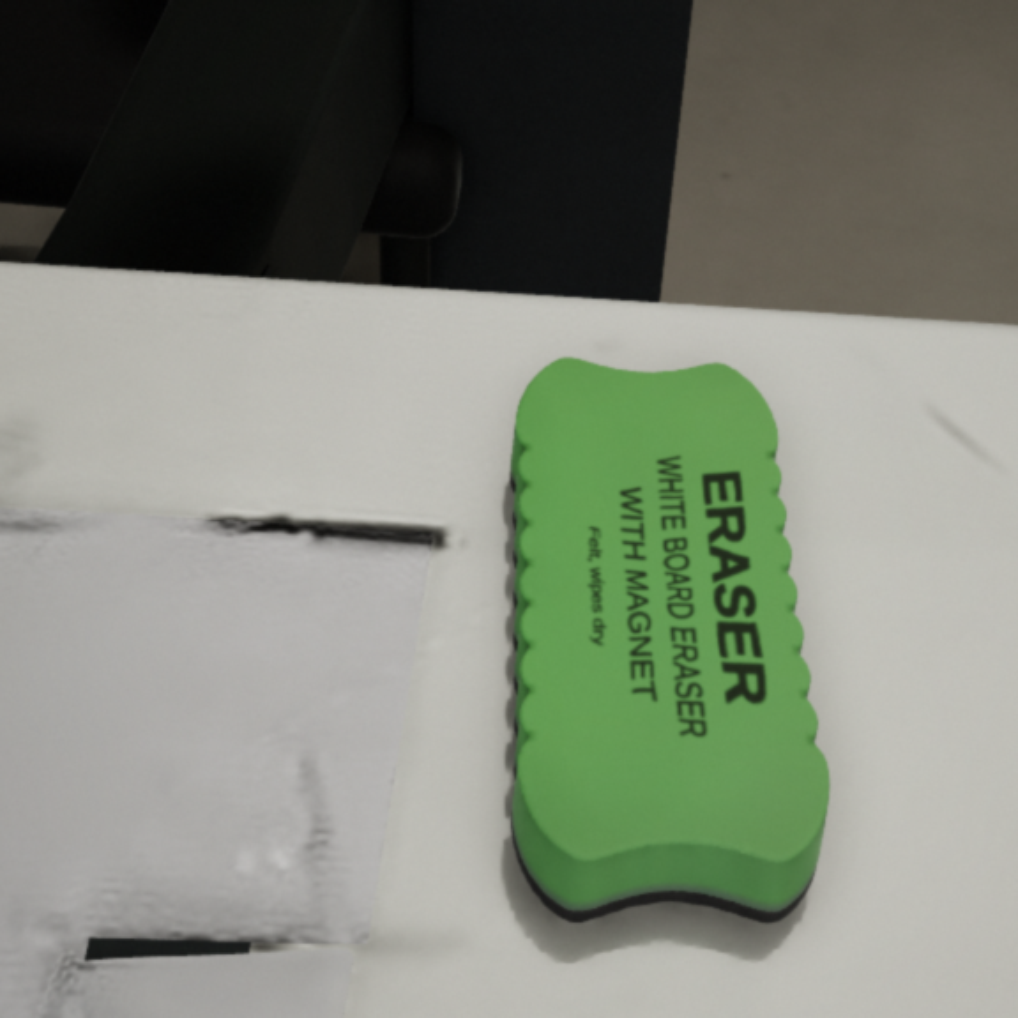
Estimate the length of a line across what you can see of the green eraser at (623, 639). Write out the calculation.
True size ≈ 5.3 cm
Edges: (512, 640), (804, 639)
Size in the image = √((804 - 512)² + (640 - 639)²) = 292 px
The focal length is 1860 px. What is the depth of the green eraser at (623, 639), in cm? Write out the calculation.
Distance = focal length · true size / size in the image = 1860 · 5.3 / 292 = 33.8 cm
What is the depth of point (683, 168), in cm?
174.9
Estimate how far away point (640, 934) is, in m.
0.312
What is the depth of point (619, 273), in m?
1.051
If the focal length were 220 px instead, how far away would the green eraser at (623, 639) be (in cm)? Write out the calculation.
Distance = focal length · true size / size in the image = 220 · 5.3 / 292 = 4.0 cm
